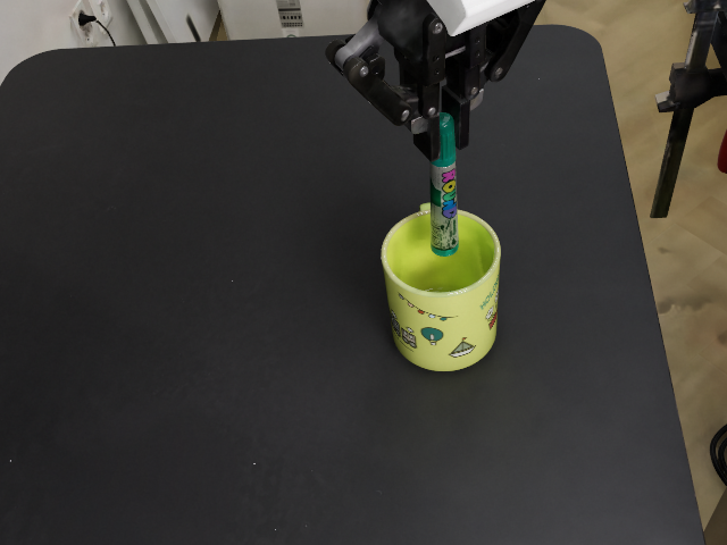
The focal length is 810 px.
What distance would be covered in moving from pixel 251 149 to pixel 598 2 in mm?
1765

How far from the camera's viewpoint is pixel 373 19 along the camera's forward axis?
1.388ft

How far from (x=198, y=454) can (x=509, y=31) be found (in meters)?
0.37

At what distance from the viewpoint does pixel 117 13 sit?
82.59 inches

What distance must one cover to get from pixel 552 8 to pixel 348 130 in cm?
166.5

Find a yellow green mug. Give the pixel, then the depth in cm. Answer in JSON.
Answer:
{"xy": [449, 335], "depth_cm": 59.0}

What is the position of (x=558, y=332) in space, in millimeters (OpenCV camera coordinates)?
(155, 47, 641)

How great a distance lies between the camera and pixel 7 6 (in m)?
1.62

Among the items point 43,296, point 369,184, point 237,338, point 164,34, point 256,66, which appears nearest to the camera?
point 237,338

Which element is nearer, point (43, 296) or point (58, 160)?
point (43, 296)

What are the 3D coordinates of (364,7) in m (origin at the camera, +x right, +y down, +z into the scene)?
(0.001, -0.589, 1.798)

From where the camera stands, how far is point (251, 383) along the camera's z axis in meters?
0.64

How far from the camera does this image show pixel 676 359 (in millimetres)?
1486

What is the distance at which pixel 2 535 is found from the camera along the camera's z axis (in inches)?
22.68

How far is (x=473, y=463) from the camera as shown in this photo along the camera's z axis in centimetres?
57.4

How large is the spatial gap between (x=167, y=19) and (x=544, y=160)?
5.244 feet

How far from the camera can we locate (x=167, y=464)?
599mm

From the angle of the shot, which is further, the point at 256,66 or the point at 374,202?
the point at 256,66
